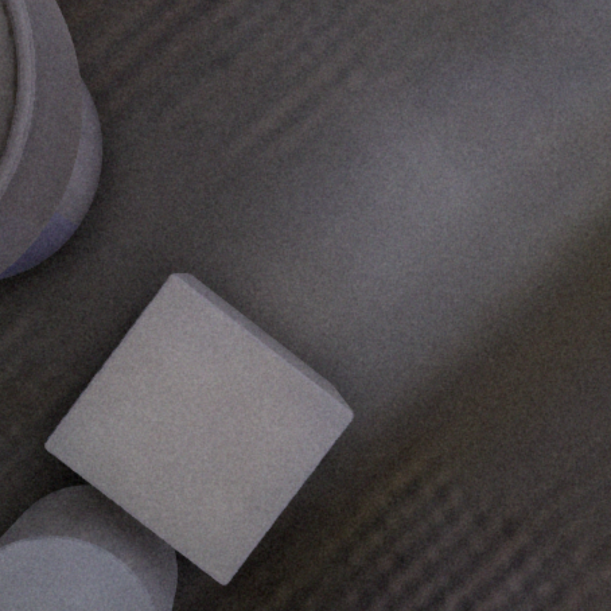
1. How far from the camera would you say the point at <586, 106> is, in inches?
5.9 in
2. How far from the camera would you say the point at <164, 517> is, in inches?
4.7 in
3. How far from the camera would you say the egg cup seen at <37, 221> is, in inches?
4.0 in
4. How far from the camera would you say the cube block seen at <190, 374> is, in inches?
4.7 in
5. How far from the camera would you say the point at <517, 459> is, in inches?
6.0 in
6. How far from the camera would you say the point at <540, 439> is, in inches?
6.0 in
